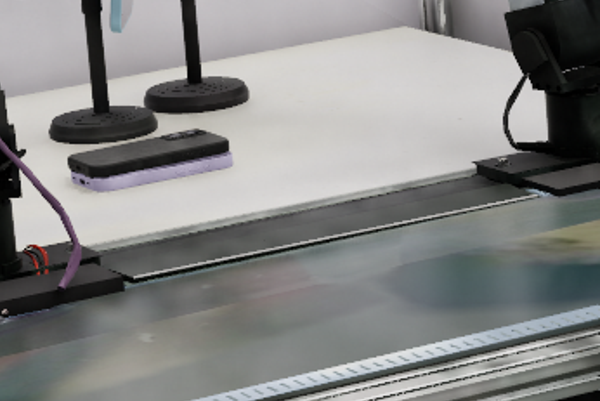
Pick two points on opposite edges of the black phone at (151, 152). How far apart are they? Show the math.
True span ≈ 16.0 cm
Endpoints: (69, 169), (226, 137)
Span in pixels = sqrt((226 - 69)^2 + (169 - 137)^2) = 160 px
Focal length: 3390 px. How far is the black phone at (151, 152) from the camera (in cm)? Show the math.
Distance from the camera = focal length * true span / span in pixels = 3390 * 16.0 / 160 = 339.0 cm
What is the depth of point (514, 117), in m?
3.427
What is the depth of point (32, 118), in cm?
365.7
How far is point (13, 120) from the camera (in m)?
3.657
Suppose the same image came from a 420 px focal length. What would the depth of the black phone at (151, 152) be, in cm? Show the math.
Distance from the camera = focal length * true span / span in pixels = 420 * 16.0 / 160 = 42.0 cm
